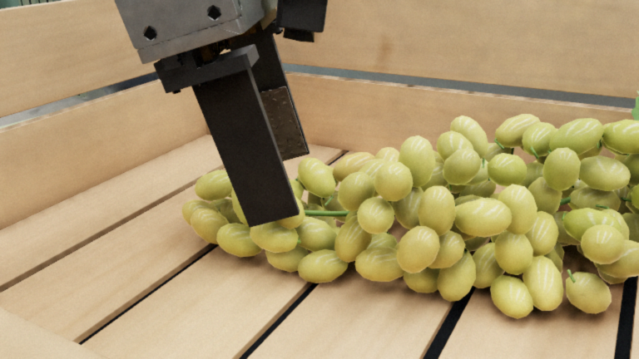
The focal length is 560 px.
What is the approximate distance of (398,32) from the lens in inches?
16.29

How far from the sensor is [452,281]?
0.269 meters

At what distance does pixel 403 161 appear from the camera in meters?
0.261

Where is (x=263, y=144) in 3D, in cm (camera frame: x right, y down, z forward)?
(-2.6, -1.6, 25.8)

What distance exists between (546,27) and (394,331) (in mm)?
226

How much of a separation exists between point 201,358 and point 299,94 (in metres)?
0.279

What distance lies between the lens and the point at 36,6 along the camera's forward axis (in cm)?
35.9

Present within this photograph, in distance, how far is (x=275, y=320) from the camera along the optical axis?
277 millimetres

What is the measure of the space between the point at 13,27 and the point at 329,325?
0.879ft

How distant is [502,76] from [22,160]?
1.078 ft

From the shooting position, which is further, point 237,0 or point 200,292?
point 200,292

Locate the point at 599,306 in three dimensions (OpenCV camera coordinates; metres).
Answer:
(0.127, 0.058, 0.255)

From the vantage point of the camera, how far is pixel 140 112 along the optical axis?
0.450m

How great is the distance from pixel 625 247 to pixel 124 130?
35.2 centimetres

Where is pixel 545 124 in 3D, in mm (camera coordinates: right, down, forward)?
(121, -30, 301)

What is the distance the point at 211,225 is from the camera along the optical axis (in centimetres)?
31.9

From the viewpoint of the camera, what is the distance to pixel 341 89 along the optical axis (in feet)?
1.500

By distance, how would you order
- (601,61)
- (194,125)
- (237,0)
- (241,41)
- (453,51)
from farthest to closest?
(194,125), (453,51), (601,61), (241,41), (237,0)

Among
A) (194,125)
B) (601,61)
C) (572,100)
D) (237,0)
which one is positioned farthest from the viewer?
(572,100)

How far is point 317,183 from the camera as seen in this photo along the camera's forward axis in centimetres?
31.4

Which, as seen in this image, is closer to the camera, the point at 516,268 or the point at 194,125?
the point at 516,268

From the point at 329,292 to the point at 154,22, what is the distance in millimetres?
157

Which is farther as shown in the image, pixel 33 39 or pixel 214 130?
pixel 33 39
